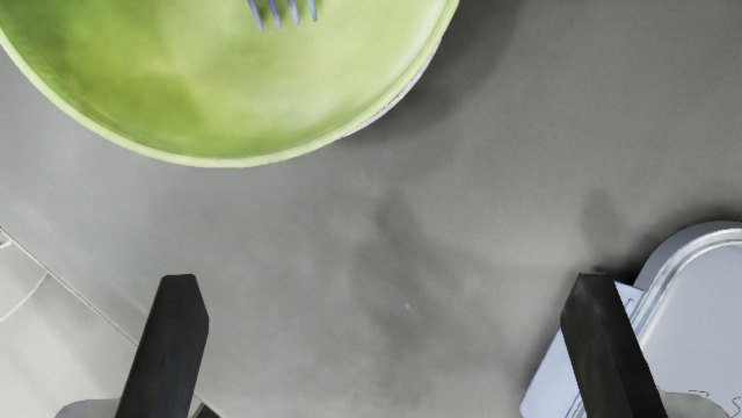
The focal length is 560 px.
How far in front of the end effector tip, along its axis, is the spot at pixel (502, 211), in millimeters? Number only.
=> 88
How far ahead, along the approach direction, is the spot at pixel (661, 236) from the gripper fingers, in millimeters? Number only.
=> 79
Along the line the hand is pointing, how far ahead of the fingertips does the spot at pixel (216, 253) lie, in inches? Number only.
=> 3.2
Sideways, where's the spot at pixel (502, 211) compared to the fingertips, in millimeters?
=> right: 57
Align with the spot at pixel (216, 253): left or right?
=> left
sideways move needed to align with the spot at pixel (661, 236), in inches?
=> right: 5.1
